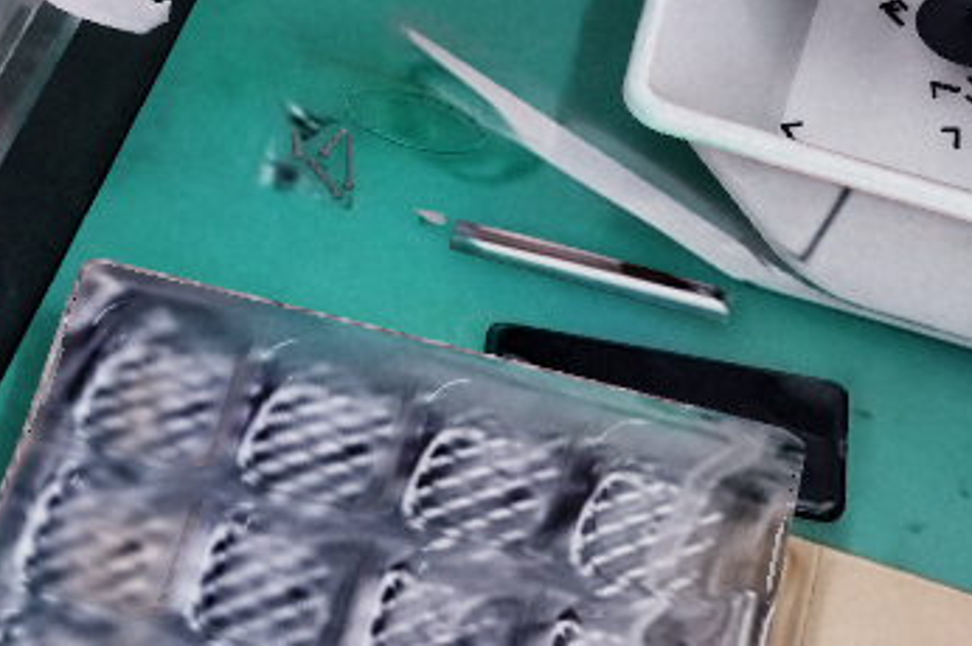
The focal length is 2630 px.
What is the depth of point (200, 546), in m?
1.080
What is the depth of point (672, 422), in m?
1.114
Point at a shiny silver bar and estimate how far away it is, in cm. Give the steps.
Position in the image: (686, 301)
Opposite edges: (452, 233), (730, 308)
Span in pixels = sqrt((730 - 452)^2 + (308 - 233)^2) = 288 px
Real span ≈ 13.6 cm
Distance from the camera = focal length * real span / span in pixels = 2630 * 13.6 / 288 = 124.2 cm
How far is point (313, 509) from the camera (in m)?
1.094
